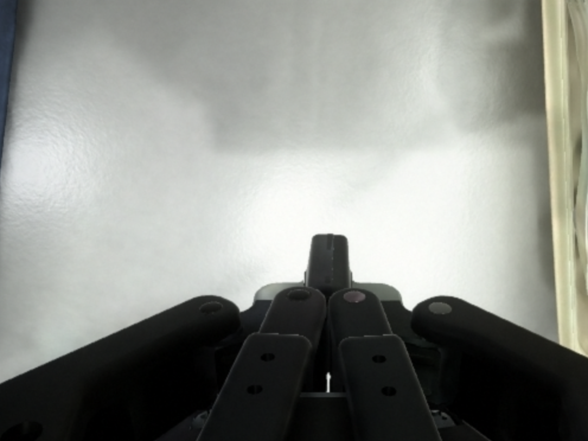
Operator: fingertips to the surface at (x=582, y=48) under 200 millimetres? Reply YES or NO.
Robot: YES
